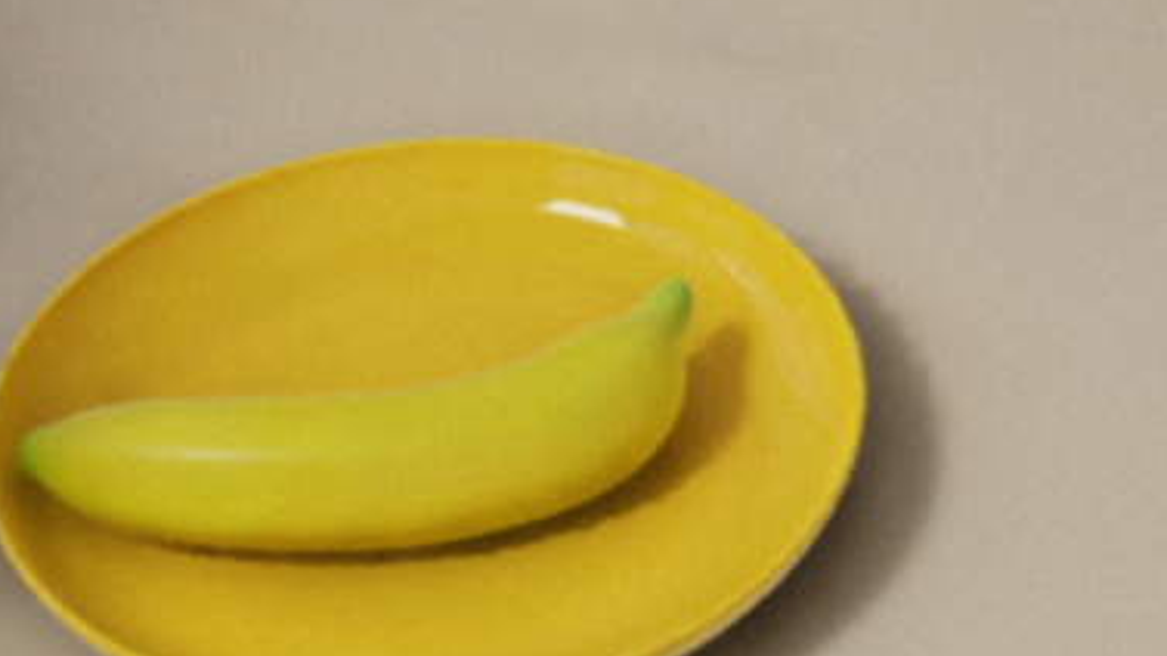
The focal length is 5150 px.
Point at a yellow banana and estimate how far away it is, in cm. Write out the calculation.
Pixel: (571, 403)
Edges: (89, 516), (683, 382)
Size in the image = sqrt((683 - 89)^2 + (516 - 382)^2) = 609 px
True size: about 13.5 cm
Depth = focal length * true size / size in the image = 5150 * 13.5 / 609 = 114.2 cm
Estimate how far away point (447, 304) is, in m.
1.21
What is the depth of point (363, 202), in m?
1.23
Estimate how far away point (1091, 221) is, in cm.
123.6
